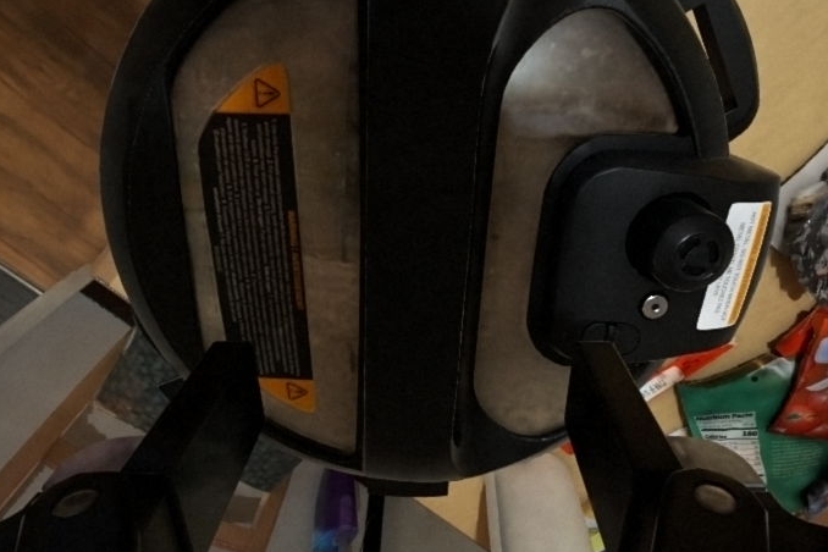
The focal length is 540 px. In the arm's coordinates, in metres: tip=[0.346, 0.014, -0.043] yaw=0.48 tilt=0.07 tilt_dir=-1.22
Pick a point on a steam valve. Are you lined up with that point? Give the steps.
Steam valve: at (675, 233)
Where the gripper would land: (422, 276)
Error right in the picture ≈ 0.081 m
Error up in the picture ≈ 0.004 m
Picture right, in the arm's axes = (cos(yaw), sin(yaw)) = (cos(0.48), sin(0.48)) = (0.887, 0.462)
Picture up, in the arm's axes = (-sin(yaw), cos(yaw)) = (-0.462, 0.887)
Move = error right * picture right + error up * picture up = 0.081 * (0.887, 0.462) + 0.004 * (-0.462, 0.887) = (0.070, 0.041) m
Goal = tip + move = (0.346, 0.014) + (0.070, 0.041) = (0.416, 0.055) m
Distance to move = sqrt(0.070^2 + 0.041^2) = 0.081 m
Lined up (within 0.02 m)? 0.081 >= 0.02, so no
